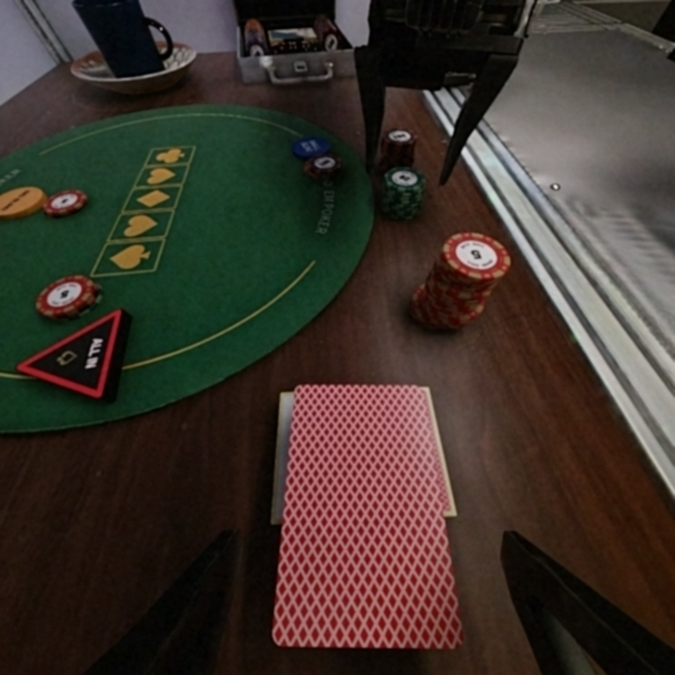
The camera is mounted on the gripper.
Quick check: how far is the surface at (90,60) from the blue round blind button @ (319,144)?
49.0 cm
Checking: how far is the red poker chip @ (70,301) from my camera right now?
19.4 cm
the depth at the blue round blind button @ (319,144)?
31.9 cm
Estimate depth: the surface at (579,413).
16.5 cm
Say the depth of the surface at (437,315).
17.7 cm
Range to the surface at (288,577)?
8.9 cm
